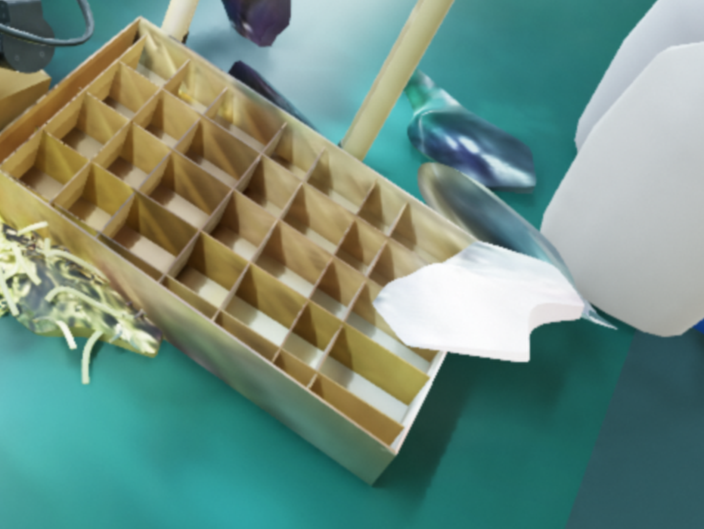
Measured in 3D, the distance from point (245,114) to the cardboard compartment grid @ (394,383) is 1.3 feet.
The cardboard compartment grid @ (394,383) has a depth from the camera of 4.0 feet.
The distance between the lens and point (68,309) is 3.7 feet.
